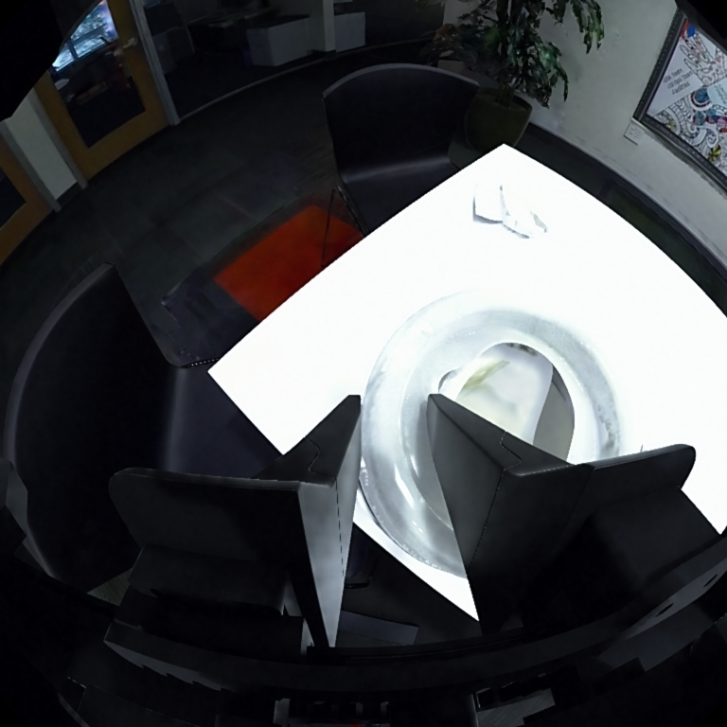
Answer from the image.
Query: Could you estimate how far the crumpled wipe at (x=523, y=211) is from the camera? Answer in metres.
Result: 0.477
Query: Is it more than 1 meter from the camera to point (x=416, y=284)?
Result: No
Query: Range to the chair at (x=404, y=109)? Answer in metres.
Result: 0.802
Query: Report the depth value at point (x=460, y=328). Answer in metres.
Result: 0.120
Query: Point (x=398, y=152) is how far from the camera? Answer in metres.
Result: 0.929
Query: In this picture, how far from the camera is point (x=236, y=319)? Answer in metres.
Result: 1.265
